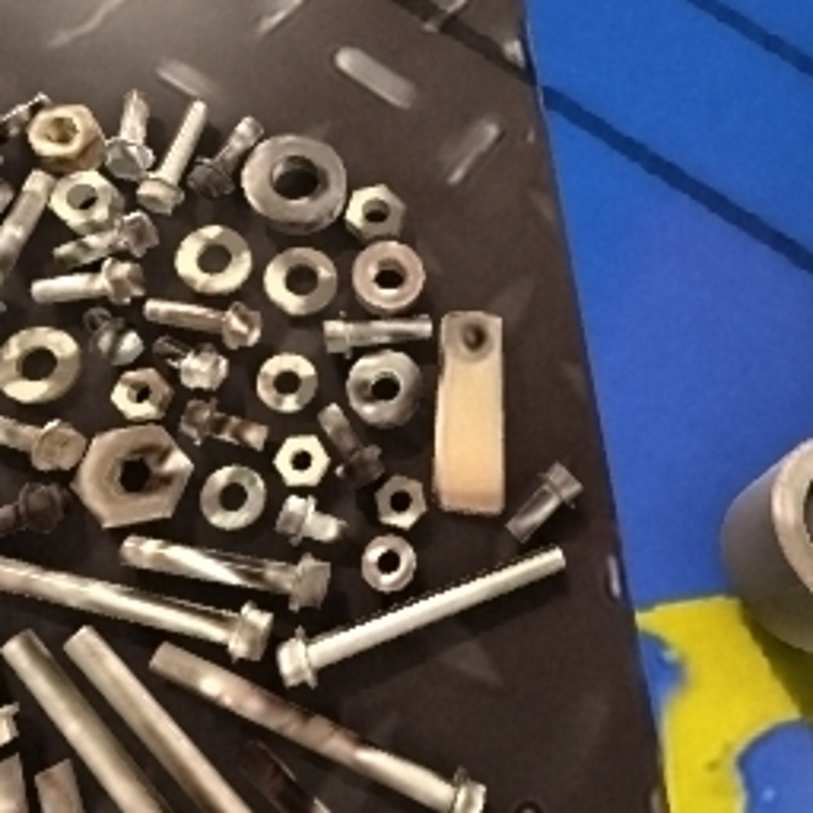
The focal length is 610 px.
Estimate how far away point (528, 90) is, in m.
0.169
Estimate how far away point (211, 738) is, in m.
0.121
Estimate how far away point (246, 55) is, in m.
0.161
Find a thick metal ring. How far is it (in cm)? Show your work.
Position in the image: (271, 211)
Edges: (242, 184), (345, 184)
Size in the image = 345 - 242 = 103 px
Physical size ~ 2.4 cm
Distance = focal length * physical size / size in the image = 610 * 2.4 / 103 = 14.2 cm
